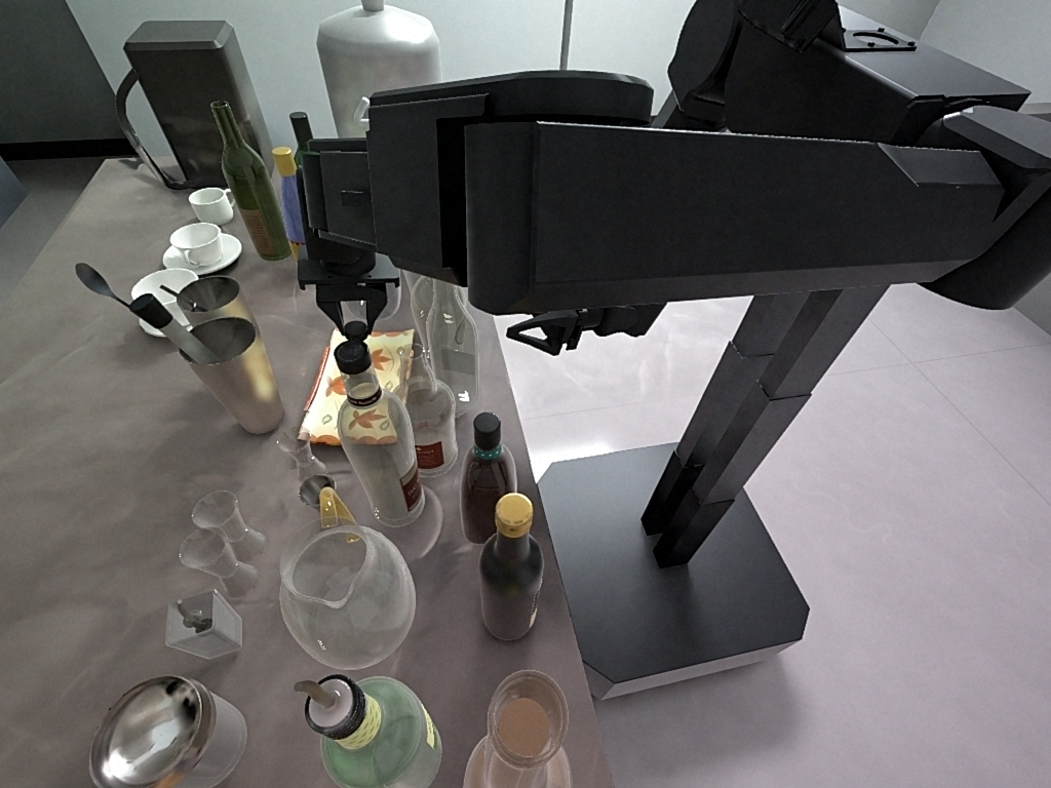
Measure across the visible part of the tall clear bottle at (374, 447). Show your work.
Physical size ≈ 7.4 cm
Edge pixels: (348, 456), (413, 434)
Apparent size = √((413 − 348)² + (456 − 434)²) = 69 px
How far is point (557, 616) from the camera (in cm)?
61.2
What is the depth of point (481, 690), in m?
0.558
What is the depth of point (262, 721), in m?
0.530
